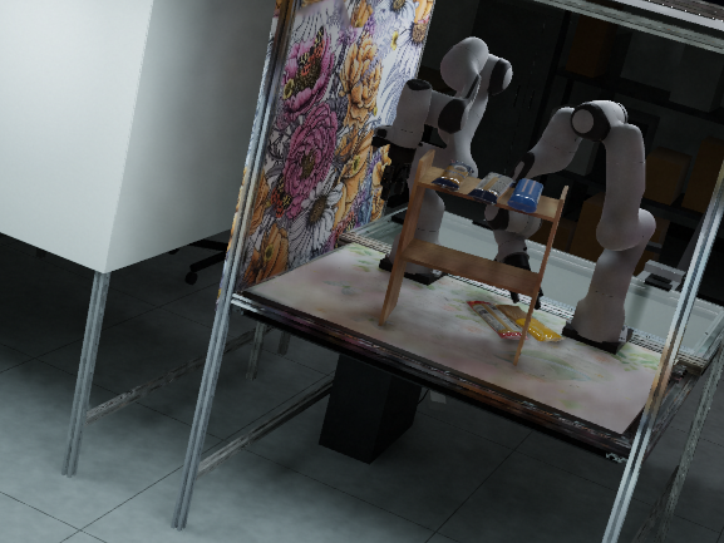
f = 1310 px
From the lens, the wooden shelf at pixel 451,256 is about 3.64 meters away.
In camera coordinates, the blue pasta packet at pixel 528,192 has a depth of 3.48 meters.
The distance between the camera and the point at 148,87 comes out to 3.67 meters.
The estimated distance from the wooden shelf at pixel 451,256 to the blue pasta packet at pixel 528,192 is 0.30 meters.
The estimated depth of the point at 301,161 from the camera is 3.86 meters.
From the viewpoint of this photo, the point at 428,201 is 3.98 meters away.
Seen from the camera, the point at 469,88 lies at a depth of 3.73 meters.
